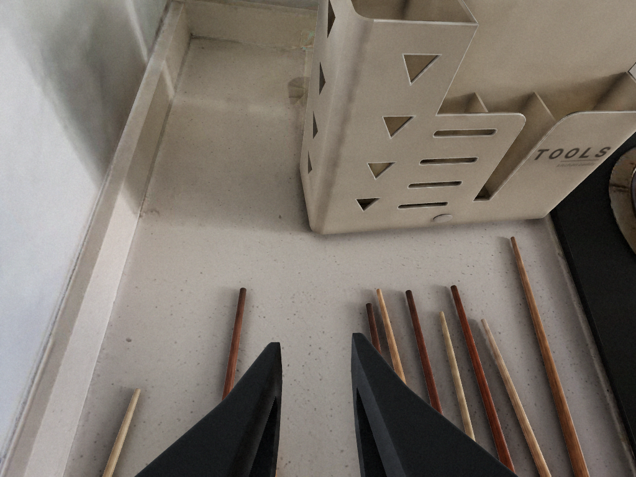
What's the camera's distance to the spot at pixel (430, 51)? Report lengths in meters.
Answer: 0.184 m
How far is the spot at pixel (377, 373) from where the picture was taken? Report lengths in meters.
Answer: 0.082 m
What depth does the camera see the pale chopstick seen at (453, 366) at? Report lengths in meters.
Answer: 0.271 m
